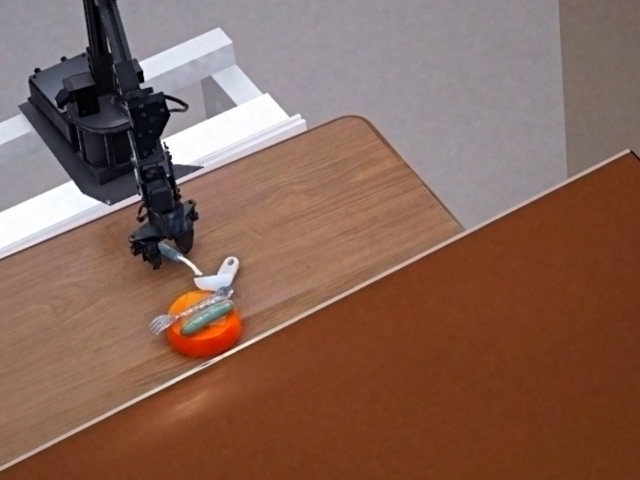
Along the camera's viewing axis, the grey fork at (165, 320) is 12.7 ft out.
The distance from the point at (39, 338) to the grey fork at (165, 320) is 0.5 ft.
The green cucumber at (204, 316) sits 12.7 ft from the camera.
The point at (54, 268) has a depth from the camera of 13.2 ft.
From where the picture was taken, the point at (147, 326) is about 12.9 ft away.
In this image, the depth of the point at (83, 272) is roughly 13.1 ft.
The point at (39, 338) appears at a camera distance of 12.9 ft.
